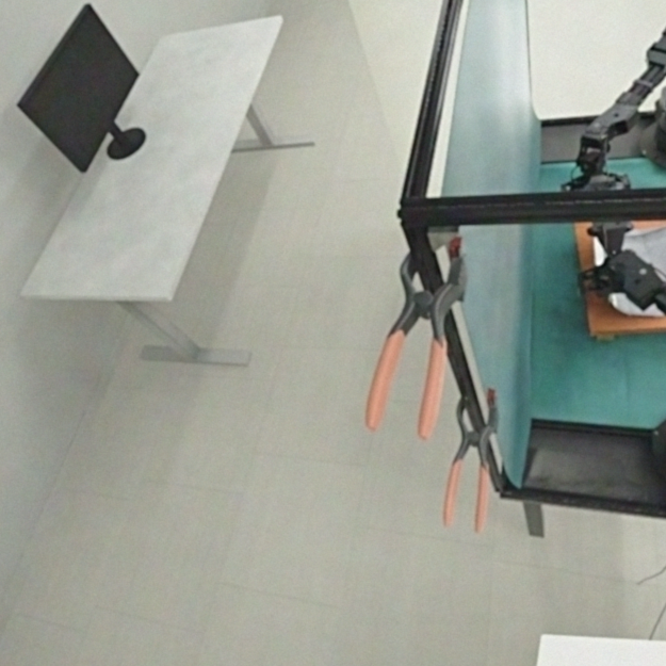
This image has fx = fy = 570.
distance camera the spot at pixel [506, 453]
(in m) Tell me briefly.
Approximately 1.22 metres.

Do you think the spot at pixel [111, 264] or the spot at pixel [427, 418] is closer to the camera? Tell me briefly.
Going with the spot at pixel [427, 418].

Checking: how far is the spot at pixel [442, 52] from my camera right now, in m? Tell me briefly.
Somewhere near 0.60 metres.

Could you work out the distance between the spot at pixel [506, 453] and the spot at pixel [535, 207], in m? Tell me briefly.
About 0.86 metres.

